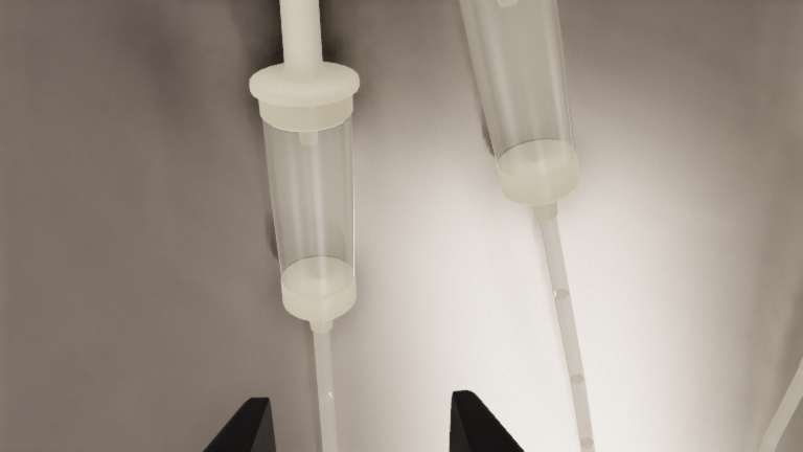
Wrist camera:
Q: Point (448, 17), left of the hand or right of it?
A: From what I can see, right.
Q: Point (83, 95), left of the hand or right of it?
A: From what I can see, left.
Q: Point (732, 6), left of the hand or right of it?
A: From what I can see, right.
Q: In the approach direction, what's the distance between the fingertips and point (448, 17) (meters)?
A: Roughly 0.045 m ahead of the tips.
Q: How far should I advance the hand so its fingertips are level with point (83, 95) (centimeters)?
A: That'd be 4.5 cm.
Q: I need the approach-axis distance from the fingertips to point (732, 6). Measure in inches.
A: Around 1.8 in forward.
